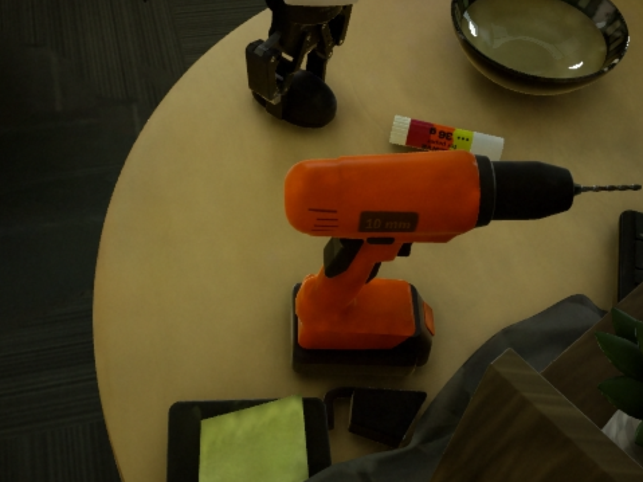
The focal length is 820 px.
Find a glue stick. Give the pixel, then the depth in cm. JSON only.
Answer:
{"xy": [415, 134], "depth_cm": 83.8}

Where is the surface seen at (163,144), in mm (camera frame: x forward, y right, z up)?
(831, -160, 97)

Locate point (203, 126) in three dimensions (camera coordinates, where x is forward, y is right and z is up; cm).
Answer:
(85.1, -12.2, 11.8)

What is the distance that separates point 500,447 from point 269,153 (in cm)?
55.4

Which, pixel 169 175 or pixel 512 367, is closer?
pixel 512 367

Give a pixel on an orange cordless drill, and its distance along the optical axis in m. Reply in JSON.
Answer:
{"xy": [473, 189], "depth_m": 0.536}

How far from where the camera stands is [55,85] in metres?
1.910

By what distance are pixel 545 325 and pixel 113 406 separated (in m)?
0.373

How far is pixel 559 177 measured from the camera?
55.0 cm

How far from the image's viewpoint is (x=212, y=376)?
2.220ft

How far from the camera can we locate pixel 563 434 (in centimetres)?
28.7

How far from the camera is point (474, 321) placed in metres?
0.733

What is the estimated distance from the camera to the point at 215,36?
2.064 meters

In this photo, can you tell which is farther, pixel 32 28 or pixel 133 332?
pixel 32 28

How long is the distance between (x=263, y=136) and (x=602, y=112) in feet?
1.250

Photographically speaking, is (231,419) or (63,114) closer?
(231,419)

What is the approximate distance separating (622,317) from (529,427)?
70 millimetres

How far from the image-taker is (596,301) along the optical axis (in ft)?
2.491

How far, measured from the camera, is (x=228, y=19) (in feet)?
6.926
